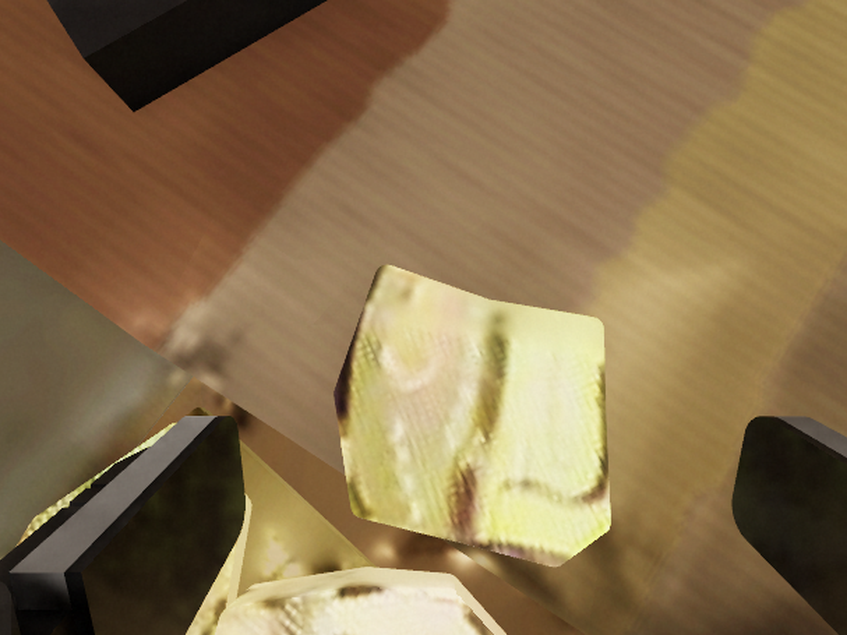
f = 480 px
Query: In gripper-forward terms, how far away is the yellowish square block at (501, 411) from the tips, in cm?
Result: approximately 2.7 cm
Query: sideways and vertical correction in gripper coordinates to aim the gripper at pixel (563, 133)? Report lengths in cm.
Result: right by 3.0 cm and up by 6.4 cm
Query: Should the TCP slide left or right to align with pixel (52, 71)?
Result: left
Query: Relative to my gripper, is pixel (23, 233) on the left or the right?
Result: left
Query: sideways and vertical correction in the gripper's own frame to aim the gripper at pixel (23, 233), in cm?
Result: left by 12.5 cm and up by 3.5 cm
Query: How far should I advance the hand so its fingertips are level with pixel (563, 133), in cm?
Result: approximately 7.1 cm
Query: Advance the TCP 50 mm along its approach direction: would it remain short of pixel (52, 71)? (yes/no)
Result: yes
